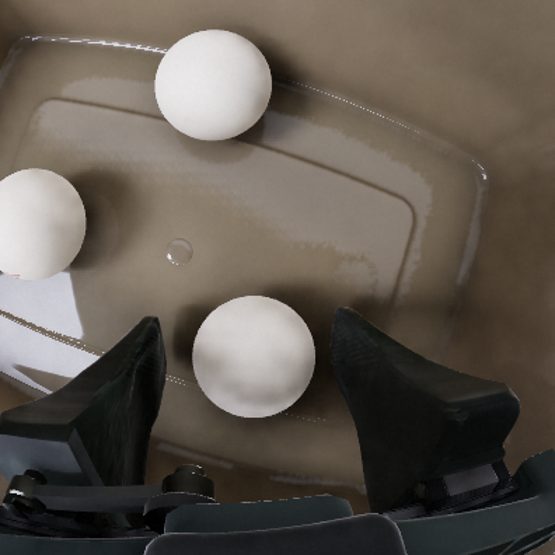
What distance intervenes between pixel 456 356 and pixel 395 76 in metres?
0.115

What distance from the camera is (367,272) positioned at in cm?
13.9

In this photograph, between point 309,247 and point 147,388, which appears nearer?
point 147,388

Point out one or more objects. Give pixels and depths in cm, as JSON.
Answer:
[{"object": "white table tennis ball", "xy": [272, 353], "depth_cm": 9.6}]

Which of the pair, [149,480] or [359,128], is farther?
[359,128]

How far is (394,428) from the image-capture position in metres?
0.072

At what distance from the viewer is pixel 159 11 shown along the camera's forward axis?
0.342ft

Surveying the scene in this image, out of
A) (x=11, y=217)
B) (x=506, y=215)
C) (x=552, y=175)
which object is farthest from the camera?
(x=506, y=215)

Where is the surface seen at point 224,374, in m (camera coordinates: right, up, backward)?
(-0.014, -0.027, -0.096)

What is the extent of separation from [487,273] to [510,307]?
21 mm

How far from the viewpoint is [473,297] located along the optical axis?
13.8 cm

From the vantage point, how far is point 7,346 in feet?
0.411

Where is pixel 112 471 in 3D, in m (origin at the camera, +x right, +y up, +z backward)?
(-0.036, -0.043, -0.064)

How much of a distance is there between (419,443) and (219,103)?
10.2cm

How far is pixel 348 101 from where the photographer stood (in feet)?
0.442

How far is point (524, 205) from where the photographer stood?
0.121m

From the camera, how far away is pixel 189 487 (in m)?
0.044

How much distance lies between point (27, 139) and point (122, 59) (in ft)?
0.180
